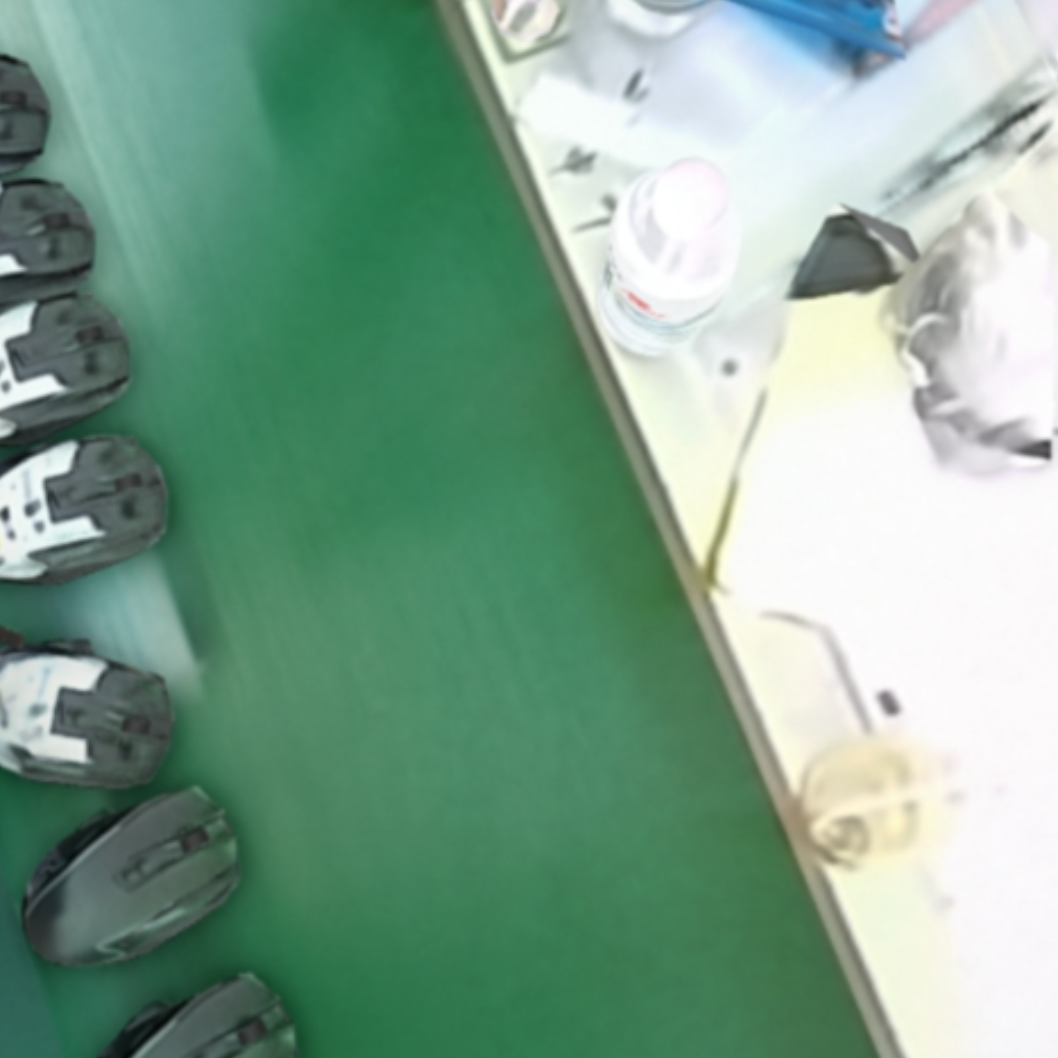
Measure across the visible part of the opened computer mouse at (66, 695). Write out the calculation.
True size ≈ 7.5 cm
Edges: (56, 783), (74, 639)
Apparent size = √((74 − 56)² + (783 − 639)²) = 145 px
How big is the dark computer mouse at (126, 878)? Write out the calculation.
True size ≈ 11.7 cm
Edges: (29, 940), (223, 818)
Apparent size = √((223 − 29)² + (940 − 818)²) = 229 px
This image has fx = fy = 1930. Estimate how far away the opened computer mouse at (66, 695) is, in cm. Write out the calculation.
Distance = focal length × true size / apparent size = 1930 × 7.5 / 145 = 99.8 cm
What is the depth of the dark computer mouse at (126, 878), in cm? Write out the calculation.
Distance = focal length × true size / apparent size = 1930 × 11.7 / 229 = 98.6 cm
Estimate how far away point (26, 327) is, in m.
1.045
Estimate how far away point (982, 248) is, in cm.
103.7
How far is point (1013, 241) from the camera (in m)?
1.031
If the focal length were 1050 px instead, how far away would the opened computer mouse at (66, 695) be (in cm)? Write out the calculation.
Distance = focal length × true size / apparent size = 1050 × 7.5 / 145 = 54.3 cm
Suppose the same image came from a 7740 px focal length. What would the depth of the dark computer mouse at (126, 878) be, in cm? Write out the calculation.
Distance = focal length × true size / apparent size = 7740 × 11.7 / 229 = 395.4 cm
